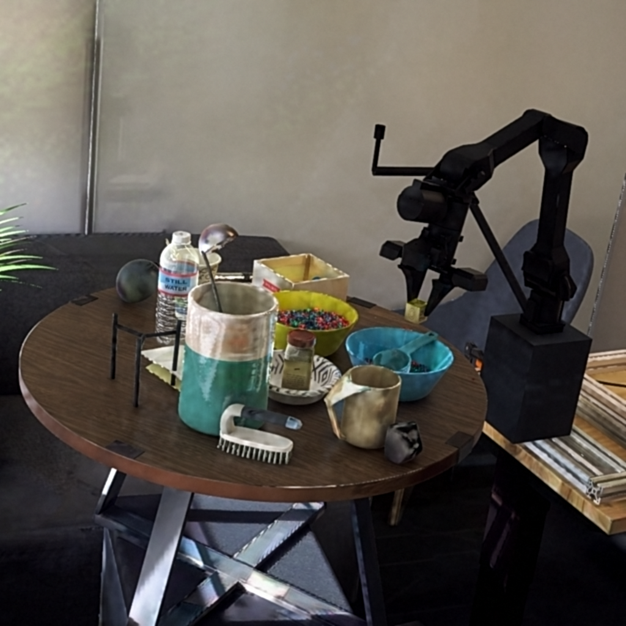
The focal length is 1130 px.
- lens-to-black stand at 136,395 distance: 1.69 m
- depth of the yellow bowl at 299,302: 2.02 m
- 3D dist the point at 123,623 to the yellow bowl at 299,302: 0.65 m
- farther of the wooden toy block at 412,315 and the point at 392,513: the point at 392,513
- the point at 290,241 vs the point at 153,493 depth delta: 0.75 m
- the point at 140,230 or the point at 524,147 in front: the point at 524,147
